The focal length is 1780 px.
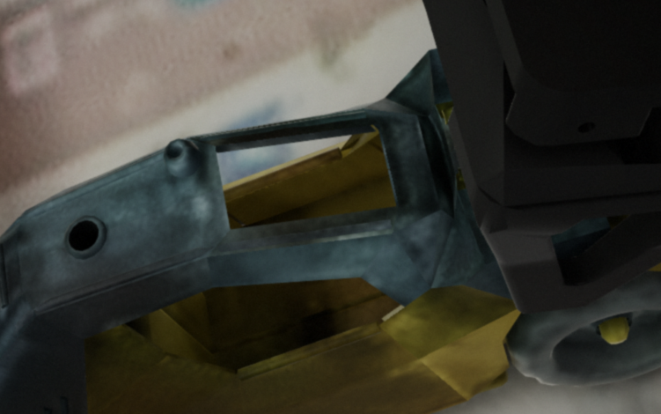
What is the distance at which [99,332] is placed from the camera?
0.344m

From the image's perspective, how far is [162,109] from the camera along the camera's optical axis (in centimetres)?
45.8

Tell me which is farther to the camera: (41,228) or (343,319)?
(343,319)

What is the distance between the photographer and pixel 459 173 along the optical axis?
338 millimetres

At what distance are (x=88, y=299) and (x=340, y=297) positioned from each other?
0.071 metres

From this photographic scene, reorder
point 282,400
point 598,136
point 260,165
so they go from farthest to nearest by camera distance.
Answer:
1. point 260,165
2. point 282,400
3. point 598,136

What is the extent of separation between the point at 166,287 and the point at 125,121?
5.14 inches

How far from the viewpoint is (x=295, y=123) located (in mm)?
349

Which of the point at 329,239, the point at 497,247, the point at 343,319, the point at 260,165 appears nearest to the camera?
the point at 497,247

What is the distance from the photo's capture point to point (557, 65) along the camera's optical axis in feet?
0.790

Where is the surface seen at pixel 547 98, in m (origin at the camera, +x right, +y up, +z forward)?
(0.029, 0.015, 0.240)

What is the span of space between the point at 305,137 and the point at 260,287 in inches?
2.48

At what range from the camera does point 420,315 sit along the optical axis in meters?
0.349

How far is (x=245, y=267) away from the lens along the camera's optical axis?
0.336m

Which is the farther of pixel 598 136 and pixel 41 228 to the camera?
pixel 41 228

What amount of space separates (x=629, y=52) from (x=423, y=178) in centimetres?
10.4

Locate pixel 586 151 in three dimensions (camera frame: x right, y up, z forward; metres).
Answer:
(0.037, 0.008, 0.256)

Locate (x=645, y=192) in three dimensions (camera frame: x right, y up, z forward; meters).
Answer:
(0.047, 0.002, 0.265)

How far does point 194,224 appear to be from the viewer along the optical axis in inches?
13.34

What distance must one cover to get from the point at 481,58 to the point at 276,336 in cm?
14.5

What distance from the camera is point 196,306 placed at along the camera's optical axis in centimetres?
39.8

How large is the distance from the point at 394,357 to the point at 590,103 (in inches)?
4.94

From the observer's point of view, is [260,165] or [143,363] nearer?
[143,363]
